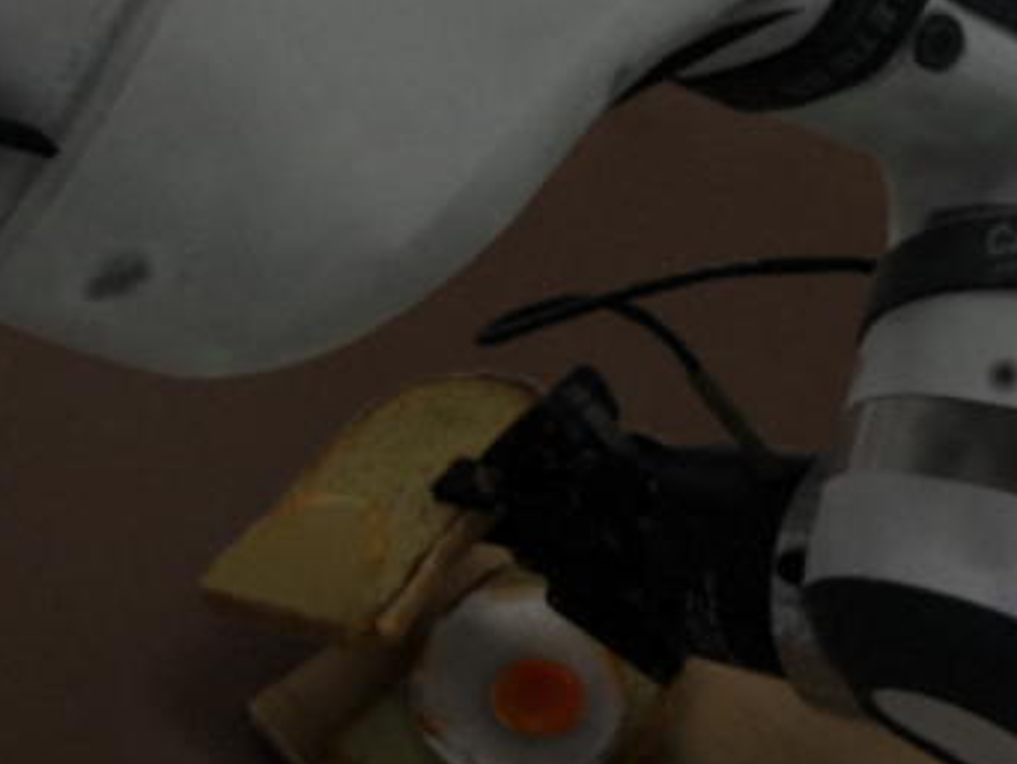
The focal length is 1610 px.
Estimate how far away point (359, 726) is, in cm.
65.4
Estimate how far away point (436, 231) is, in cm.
26.9
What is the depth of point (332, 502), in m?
0.672
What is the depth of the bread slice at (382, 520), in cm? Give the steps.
Actual size ≈ 15.0 cm
Edges: (277, 632), (520, 376)
Size in the image = √((520 − 277)² + (632 − 376)²) = 353 px
Distance = focal length × actual size ÷ size in the image = 1610 × 15.0 ÷ 353 = 68.4 cm
